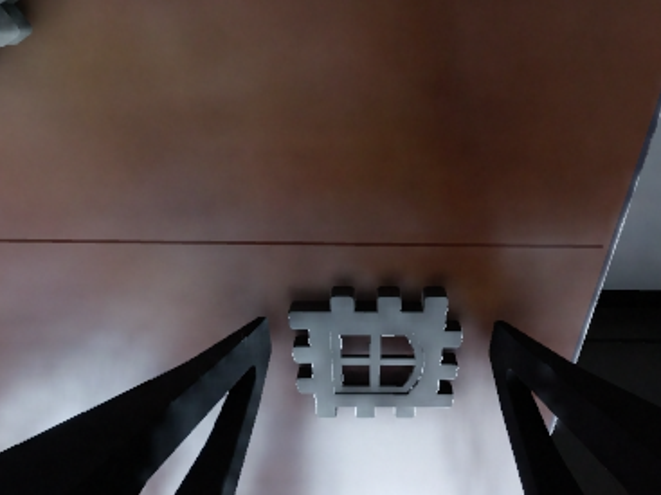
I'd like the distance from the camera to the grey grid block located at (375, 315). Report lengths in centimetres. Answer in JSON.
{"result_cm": 10.7}
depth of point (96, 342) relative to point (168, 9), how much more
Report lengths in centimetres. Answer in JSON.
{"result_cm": 5.3}
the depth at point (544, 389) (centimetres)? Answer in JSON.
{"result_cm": 7.7}
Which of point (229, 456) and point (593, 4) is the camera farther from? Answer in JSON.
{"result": "point (229, 456)"}
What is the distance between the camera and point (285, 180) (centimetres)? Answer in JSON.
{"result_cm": 9.6}
